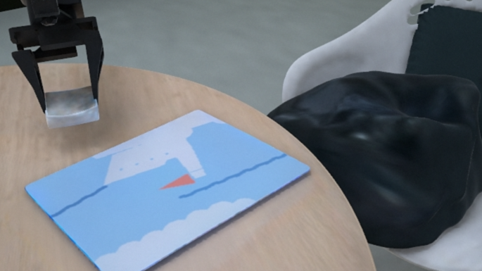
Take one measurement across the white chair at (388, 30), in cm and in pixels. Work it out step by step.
True size ~ 13.9 cm
Opposite edges: (376, 12), (407, 60)
Size in the image = sqrt((407 - 376)**2 + (60 - 12)**2) = 57 px
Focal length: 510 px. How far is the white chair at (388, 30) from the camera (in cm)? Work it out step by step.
Depth = focal length * true size / size in the image = 510 * 13.9 / 57 = 124.4 cm
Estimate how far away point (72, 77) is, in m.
0.817
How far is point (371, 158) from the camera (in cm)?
88.0
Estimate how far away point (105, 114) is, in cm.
71.4
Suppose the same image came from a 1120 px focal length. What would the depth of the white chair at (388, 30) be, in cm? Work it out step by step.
Depth = focal length * true size / size in the image = 1120 * 13.9 / 57 = 273.1 cm
